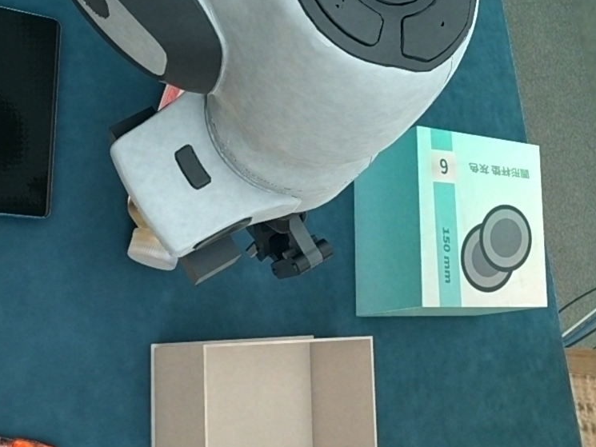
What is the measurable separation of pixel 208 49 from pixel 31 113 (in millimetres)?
369

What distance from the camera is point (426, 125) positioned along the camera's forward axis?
2.821 ft

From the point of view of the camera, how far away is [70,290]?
62.9 centimetres

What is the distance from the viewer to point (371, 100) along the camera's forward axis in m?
0.269

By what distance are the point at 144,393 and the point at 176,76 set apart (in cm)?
40.0

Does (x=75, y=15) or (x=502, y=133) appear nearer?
(x=75, y=15)

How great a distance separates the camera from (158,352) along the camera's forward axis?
0.653 metres

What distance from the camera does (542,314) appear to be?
0.928 meters

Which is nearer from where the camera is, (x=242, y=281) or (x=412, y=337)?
(x=242, y=281)

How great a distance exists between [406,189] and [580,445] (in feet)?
1.396

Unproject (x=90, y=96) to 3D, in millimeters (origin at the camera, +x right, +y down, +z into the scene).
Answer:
(-172, -105, 656)

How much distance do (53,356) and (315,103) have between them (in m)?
0.418

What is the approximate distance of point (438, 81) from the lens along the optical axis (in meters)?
0.275

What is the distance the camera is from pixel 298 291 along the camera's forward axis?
748 mm

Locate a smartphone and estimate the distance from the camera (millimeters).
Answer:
(7, 41), 614 millimeters

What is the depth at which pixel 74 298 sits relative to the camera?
630 mm

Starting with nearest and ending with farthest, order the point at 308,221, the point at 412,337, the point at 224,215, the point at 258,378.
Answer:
the point at 224,215 < the point at 258,378 < the point at 308,221 < the point at 412,337

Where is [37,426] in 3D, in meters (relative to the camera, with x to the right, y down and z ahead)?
(-0.199, 0.155, 0.605)
